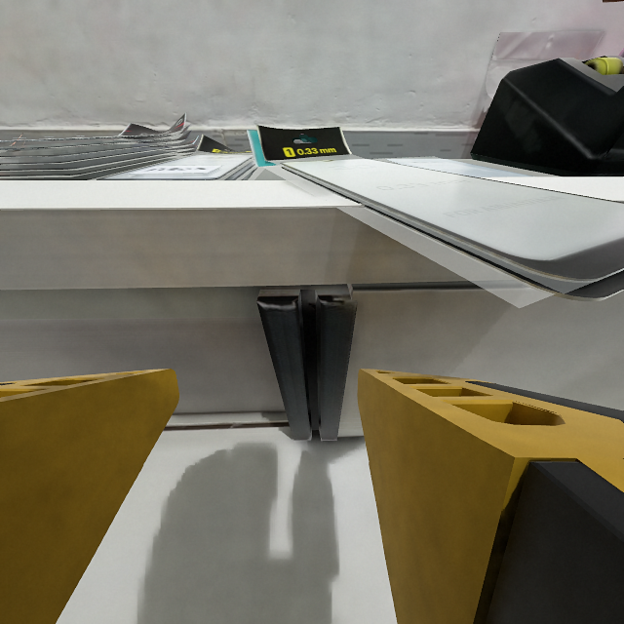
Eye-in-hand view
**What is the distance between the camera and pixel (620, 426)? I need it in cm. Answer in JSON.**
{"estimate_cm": 2.2}

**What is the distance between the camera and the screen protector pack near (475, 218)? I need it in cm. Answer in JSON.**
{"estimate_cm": 5.1}

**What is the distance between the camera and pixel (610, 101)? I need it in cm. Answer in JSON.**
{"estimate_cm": 13.6}

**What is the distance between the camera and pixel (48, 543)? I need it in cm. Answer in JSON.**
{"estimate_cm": 3.9}

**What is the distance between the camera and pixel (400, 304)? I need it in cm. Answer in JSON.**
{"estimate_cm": 9.3}

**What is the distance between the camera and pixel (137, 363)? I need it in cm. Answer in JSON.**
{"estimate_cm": 15.5}

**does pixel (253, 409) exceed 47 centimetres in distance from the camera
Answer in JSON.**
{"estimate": false}

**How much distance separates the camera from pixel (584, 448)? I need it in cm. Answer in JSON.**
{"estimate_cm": 1.8}

